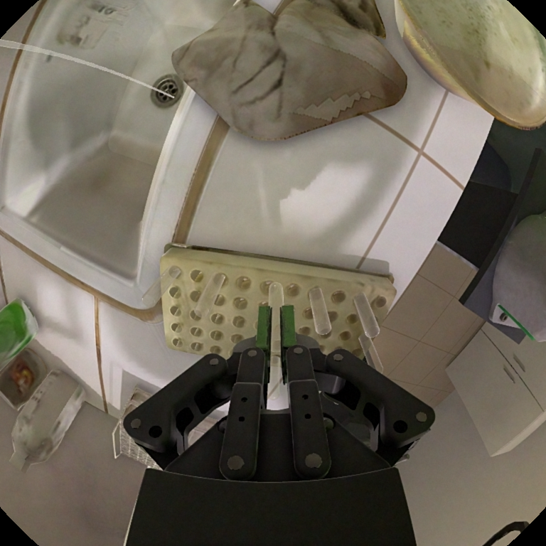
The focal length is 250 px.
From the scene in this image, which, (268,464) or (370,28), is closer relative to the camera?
(268,464)

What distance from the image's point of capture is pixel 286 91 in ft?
0.463

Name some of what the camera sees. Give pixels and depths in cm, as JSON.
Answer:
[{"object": "cloth towel", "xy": [284, 60], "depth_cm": 12.8}, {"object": "translucent bottle", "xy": [62, 407], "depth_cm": 28.7}, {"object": "clear tube", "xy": [321, 321], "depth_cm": 16.4}]

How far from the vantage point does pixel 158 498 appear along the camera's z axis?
28 millimetres

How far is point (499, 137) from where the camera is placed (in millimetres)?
503

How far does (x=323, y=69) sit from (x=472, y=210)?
36.1cm

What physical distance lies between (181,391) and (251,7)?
0.842 feet

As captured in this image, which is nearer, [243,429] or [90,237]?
[243,429]

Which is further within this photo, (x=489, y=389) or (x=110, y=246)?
(x=489, y=389)

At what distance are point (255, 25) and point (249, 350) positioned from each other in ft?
0.719

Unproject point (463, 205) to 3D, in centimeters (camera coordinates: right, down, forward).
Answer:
(34.3, -12.1, 34.4)

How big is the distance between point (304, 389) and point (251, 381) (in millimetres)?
24

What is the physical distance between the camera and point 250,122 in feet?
0.529

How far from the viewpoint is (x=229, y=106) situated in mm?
155

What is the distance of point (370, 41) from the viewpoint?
121mm

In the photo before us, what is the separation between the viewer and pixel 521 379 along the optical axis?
2.905 feet

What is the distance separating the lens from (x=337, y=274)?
0.215 metres

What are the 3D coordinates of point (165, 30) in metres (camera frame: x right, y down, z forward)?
(-0.212, -0.477, 0.286)
